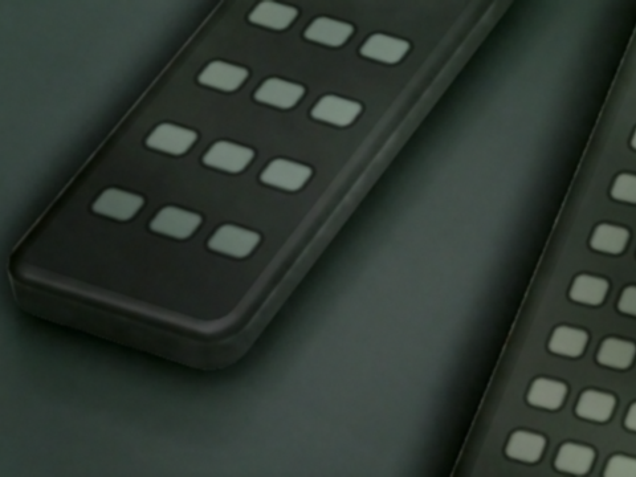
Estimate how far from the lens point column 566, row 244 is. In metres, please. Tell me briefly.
I'd estimate 0.384m.
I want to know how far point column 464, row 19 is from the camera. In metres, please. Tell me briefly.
Estimated at 0.402m.
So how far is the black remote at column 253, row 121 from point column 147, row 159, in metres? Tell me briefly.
It comes to 0.020m.
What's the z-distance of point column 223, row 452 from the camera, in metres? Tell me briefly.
Close to 0.392m.
